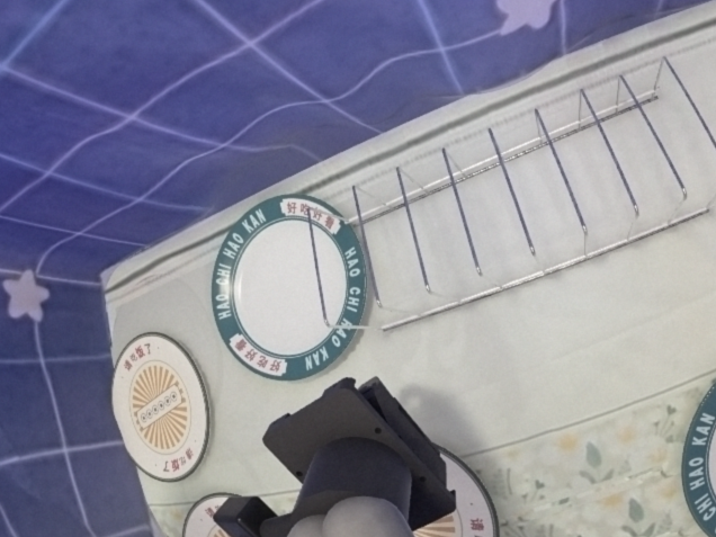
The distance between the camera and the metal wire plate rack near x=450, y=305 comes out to 40 centimeters.
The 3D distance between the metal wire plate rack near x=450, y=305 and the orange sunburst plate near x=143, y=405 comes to 40 centimeters.
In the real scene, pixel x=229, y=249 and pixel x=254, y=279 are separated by 4 centimeters, point to point.
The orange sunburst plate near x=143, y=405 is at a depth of 57 centimeters.
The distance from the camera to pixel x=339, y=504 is 21 centimeters.
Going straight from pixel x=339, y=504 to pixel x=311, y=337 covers 27 centimeters.
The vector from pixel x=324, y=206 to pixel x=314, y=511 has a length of 30 centimeters.
